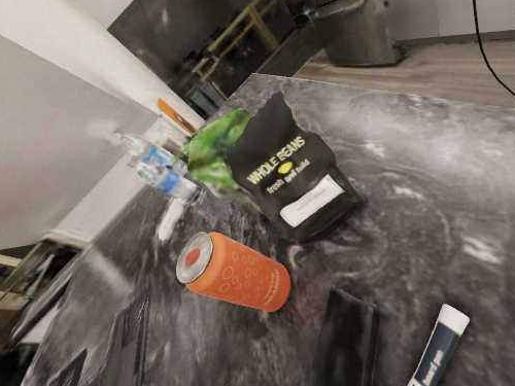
| the water bottle @ <157, 177> / the orange drink can @ <201, 268> distance | 42cm |
| the large black bag @ <325, 199> width estimate | 12cm |
| the large black bag @ <325, 199> max extent | 20cm |
| farther from lens, the large black bag @ <325, 199> or the orange drink can | the large black bag |
